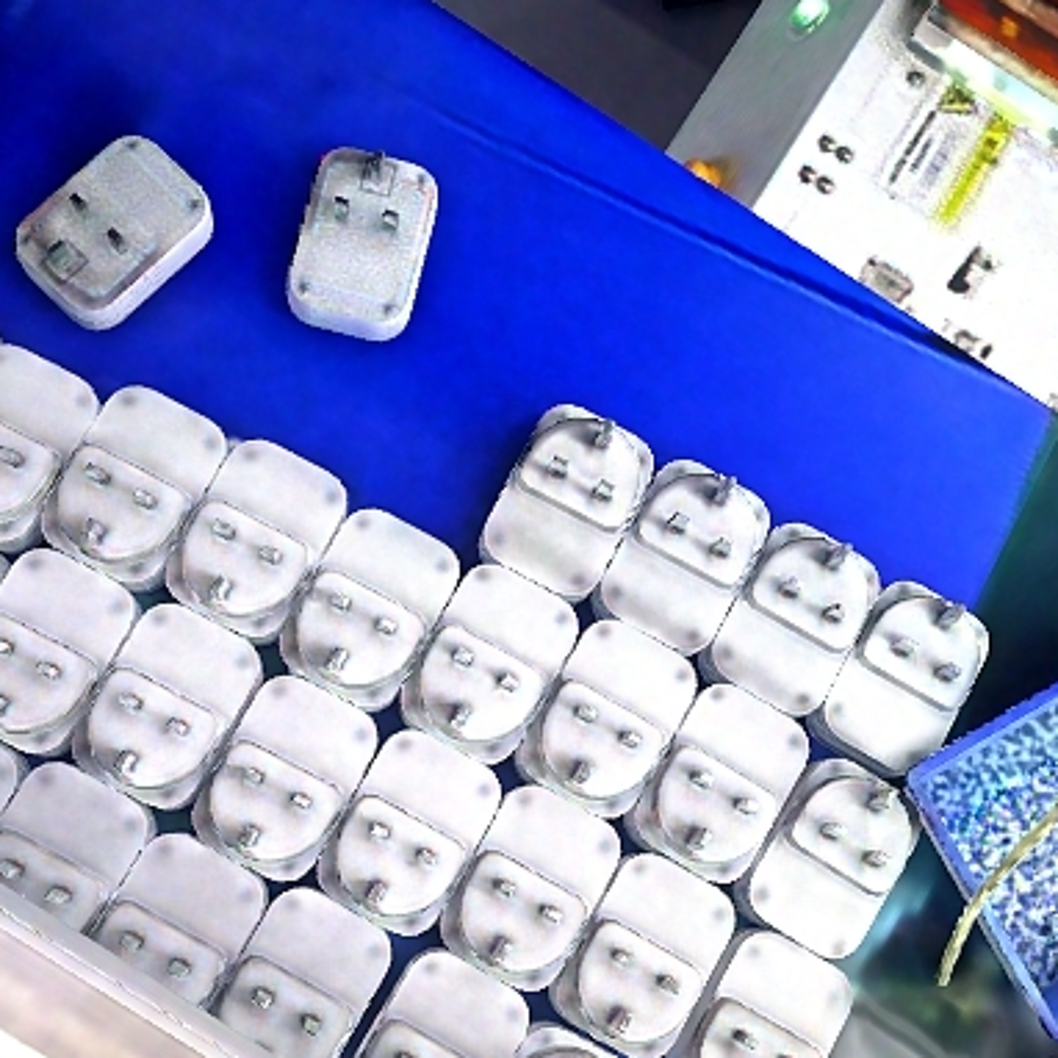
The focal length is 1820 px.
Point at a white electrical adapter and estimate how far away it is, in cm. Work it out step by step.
Pixel: (308, 771)
Edges: (238, 863), (332, 694)
Size in pixels = sqrt((332 - 238)^2 + (863 - 694)^2) = 193 px
Actual size ≈ 8.0 cm
Distance from the camera = focal length * actual size / size in pixels = 1820 * 8.0 / 193 = 75.4 cm
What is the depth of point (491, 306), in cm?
84.6
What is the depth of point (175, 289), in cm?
82.7
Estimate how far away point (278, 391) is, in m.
0.826
